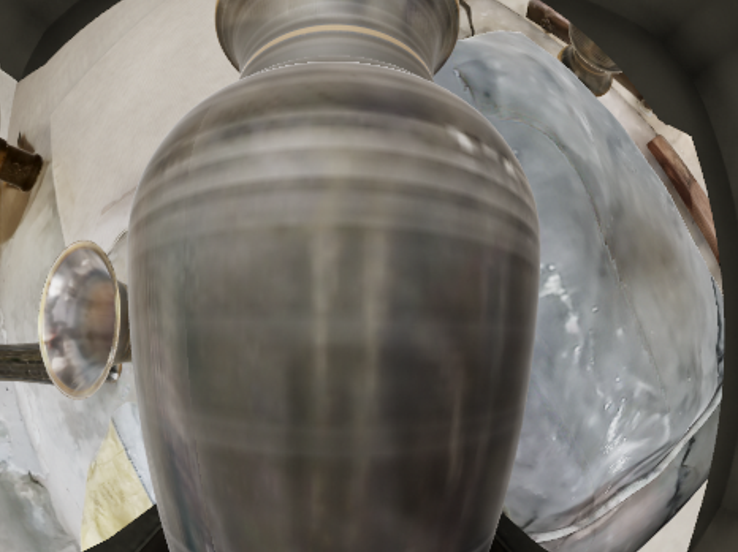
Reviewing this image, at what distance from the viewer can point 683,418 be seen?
0.153 metres

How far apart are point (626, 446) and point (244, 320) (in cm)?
25.2

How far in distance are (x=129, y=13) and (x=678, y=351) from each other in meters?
1.551

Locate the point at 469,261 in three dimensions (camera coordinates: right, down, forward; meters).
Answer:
(0.013, -0.002, 0.043)

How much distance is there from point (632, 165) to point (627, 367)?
15.2cm

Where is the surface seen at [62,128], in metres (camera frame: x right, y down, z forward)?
(-0.926, -0.473, 0.743)

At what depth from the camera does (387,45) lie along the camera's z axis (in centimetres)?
7.1

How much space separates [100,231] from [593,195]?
835 mm

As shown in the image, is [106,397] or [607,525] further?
[106,397]

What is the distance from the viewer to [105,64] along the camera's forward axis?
0.755 m

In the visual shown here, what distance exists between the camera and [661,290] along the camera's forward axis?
0.560ft

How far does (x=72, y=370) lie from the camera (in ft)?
0.596

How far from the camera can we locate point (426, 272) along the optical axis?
0.041m

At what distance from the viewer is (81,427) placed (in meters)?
0.556

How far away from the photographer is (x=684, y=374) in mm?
156

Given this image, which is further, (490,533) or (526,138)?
(526,138)

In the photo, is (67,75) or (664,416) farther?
(67,75)
